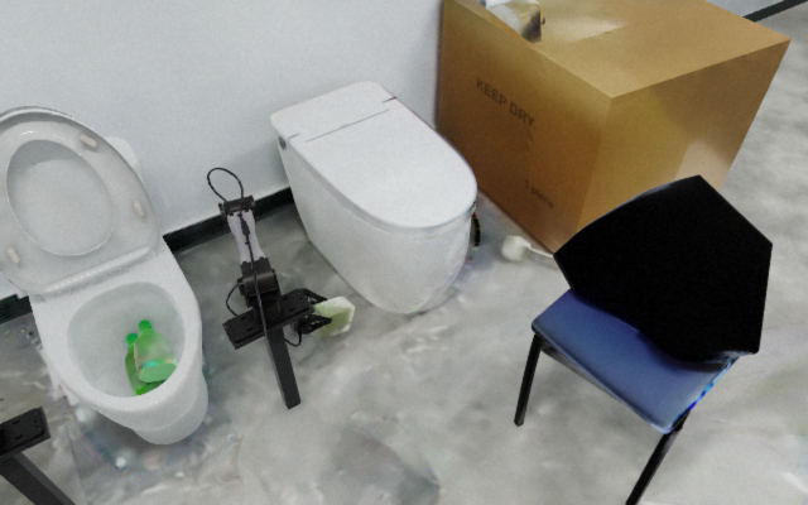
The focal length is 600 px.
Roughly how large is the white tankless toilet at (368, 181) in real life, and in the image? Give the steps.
True size: about 74.3 cm
Edge pixels: (291, 104), (458, 271)
Size in the image = sqrt((458 - 291)^2 + (271 - 104)^2) = 236 px
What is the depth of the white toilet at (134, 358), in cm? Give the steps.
True size: about 49.0 cm
Edge pixels: (99, 279), (171, 443)
Size in the image = sqrt((171 - 99)^2 + (443 - 279)^2) = 179 px
Distance = focal length * true size / size in the image = 600 * 49.0 / 179 = 164.2 cm
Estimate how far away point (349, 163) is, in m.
1.75
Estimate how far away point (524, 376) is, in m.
1.58
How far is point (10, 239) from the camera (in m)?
1.42
